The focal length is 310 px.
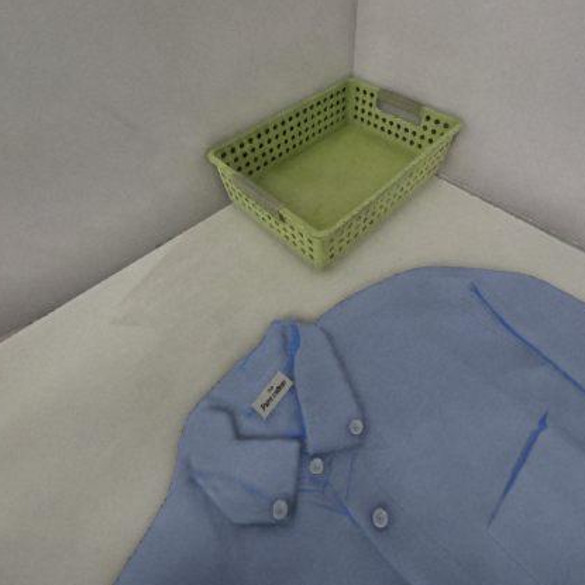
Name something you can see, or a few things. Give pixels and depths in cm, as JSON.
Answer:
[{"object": "green plastic basket", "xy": [361, 164], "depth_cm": 45.1}]

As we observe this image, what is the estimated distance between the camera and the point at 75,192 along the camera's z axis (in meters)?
0.330

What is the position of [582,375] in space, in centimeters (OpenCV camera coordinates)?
(26.9, 7.2, 26.7)

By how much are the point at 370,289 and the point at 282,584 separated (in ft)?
0.792

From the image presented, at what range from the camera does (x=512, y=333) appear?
299mm

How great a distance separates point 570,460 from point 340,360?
0.198m

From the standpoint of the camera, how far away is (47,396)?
33.8 cm

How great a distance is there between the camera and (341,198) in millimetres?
419

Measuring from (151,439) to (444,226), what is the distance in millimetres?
396

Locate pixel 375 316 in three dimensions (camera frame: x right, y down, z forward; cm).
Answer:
(9.4, 1.9, 32.7)

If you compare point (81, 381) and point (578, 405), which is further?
point (81, 381)

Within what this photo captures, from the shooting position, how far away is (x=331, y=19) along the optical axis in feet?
1.171

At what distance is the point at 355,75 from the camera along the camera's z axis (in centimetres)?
44.4

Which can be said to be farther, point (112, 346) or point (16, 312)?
point (16, 312)

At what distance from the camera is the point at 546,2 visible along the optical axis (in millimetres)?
227

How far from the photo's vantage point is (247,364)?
0.318 metres

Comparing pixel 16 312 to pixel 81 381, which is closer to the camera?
pixel 81 381

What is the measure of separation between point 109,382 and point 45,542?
4.38 inches
